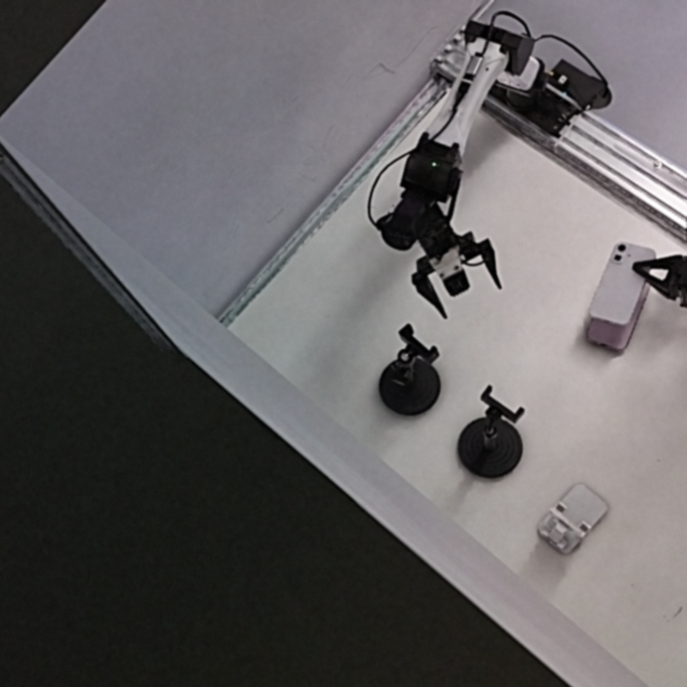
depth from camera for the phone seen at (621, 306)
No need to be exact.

2.0 meters

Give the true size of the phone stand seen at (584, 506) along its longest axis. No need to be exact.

0.1 meters

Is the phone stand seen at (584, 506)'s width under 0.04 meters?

No

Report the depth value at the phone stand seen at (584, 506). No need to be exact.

2.0 meters

